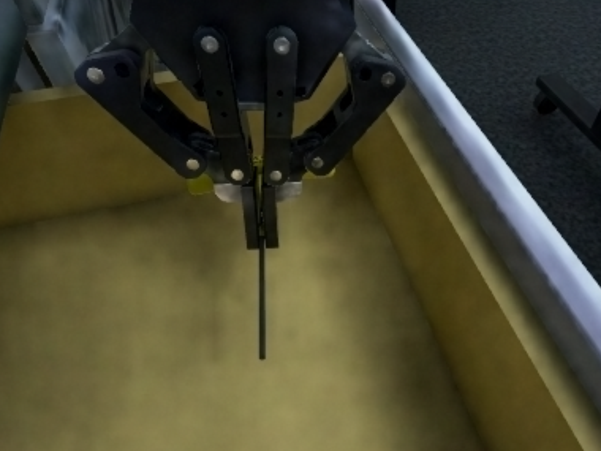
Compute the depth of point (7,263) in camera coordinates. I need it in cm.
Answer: Around 34.2 cm
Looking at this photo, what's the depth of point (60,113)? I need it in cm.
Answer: Around 30.5 cm
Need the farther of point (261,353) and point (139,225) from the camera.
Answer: Point (139,225)
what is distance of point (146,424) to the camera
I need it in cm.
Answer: Around 26.0 cm
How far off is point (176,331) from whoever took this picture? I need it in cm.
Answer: Around 29.5 cm
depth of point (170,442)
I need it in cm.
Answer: Around 25.3 cm
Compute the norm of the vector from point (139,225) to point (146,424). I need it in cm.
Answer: Around 14.6 cm
